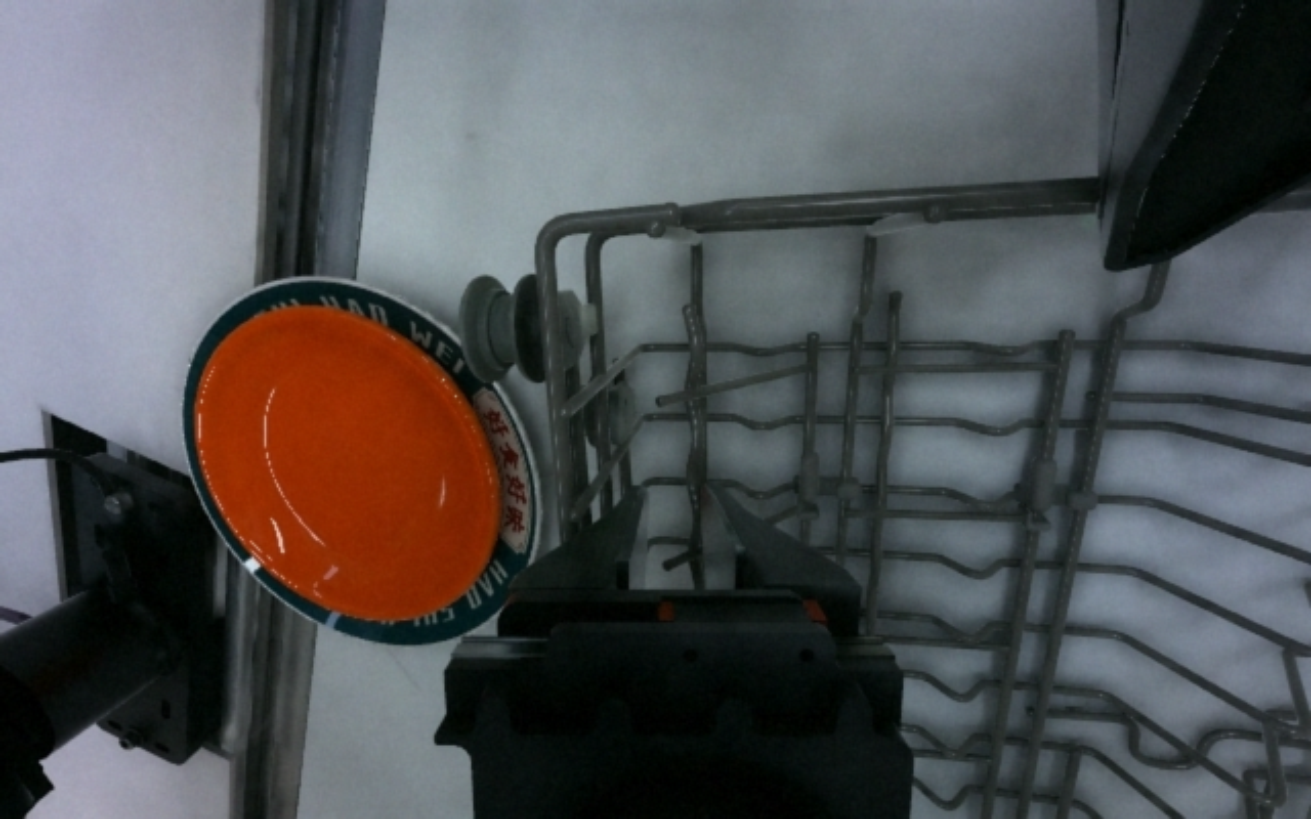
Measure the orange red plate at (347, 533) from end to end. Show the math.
True span ≈ 15.1 cm
Edges: (224, 340), (471, 586)
Apparent span = sqrt((471 - 224)^2 + (586 - 340)^2) = 349 px
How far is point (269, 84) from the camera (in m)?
0.22
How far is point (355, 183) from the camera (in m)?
0.24
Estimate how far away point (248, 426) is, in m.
0.26
